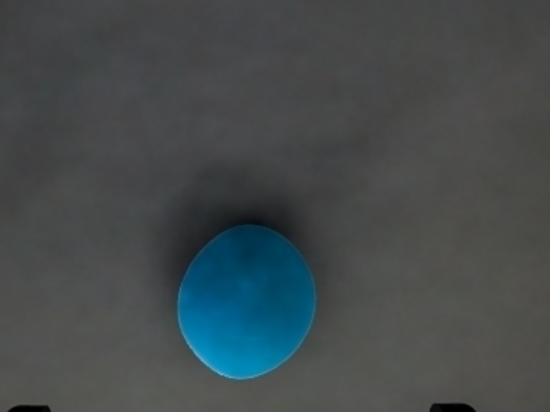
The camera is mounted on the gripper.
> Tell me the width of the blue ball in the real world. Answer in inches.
1.3
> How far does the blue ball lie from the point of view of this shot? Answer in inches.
4.8
